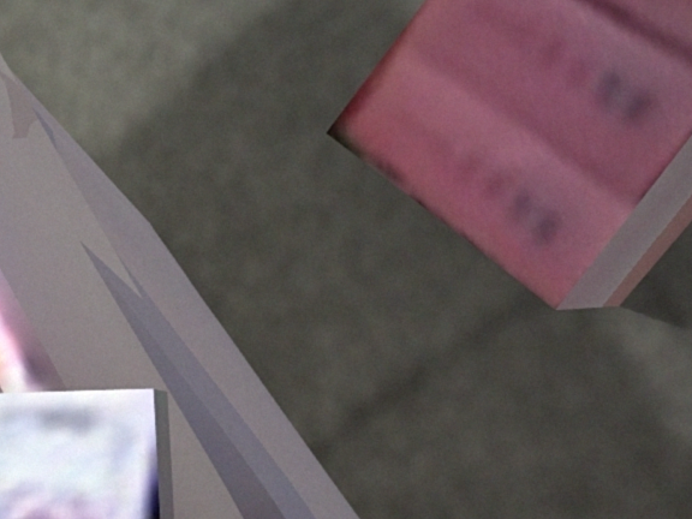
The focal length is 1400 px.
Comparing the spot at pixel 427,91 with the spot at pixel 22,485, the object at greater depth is the spot at pixel 427,91.
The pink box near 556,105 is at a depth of 306 mm.
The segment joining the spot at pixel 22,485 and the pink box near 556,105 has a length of 154 mm.
